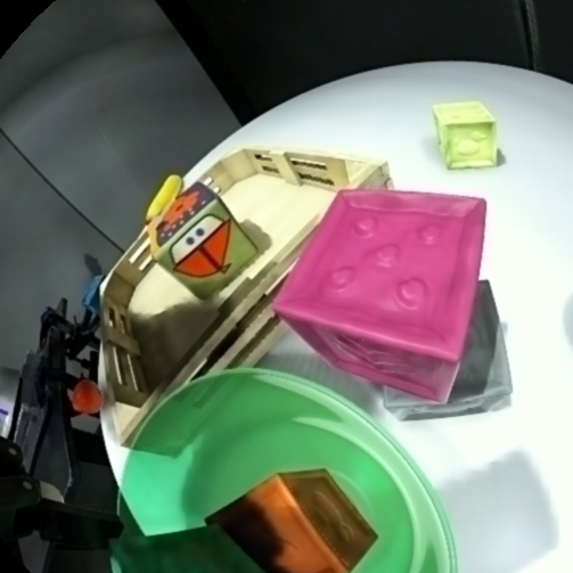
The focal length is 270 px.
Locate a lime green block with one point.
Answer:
(465, 140)

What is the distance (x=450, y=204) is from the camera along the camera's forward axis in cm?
7.1

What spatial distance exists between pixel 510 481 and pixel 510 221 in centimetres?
18.7

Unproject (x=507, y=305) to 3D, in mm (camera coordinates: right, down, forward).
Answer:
(140, 11, 133)

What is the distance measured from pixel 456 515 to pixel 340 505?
0.065 meters

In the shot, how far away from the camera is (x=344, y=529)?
0.288 ft

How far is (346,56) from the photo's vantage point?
0.751 m

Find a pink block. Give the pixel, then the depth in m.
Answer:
(357, 310), 0.068 m

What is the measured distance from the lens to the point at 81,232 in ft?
3.626

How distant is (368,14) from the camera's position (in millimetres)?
536

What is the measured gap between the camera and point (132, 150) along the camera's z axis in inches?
44.40

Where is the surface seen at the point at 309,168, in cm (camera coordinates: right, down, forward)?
(2.2, -12.5, 26.9)

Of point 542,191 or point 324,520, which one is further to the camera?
point 542,191

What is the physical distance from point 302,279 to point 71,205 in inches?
58.53

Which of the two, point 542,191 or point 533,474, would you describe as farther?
point 542,191

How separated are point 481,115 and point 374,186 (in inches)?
5.61

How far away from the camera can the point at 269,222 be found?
294 mm

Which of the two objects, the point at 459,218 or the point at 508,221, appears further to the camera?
the point at 508,221

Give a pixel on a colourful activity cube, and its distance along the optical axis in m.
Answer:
(203, 224), 0.224 m

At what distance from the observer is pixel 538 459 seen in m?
0.077
